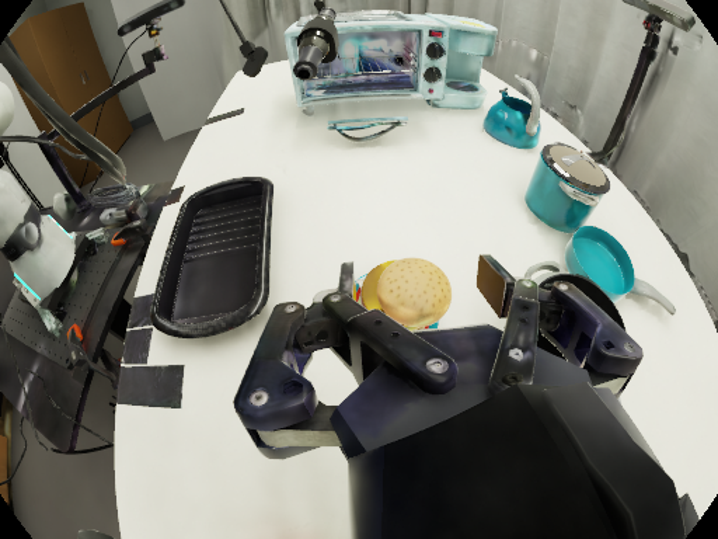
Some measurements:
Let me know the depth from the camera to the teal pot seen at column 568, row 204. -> 309 millimeters
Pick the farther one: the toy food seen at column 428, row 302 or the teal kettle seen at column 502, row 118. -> the teal kettle
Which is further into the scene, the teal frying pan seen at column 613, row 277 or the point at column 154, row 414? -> the teal frying pan seen at column 613, row 277
